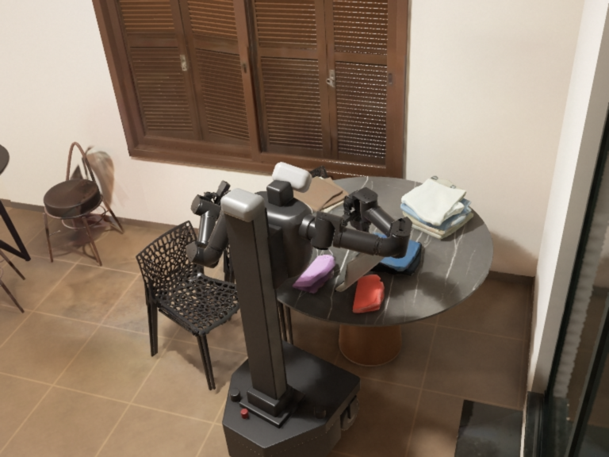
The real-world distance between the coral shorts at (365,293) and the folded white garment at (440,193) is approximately 0.76 m.
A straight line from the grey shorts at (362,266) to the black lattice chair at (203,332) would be 0.96 m long.
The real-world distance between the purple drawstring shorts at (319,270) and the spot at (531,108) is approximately 1.47 m.
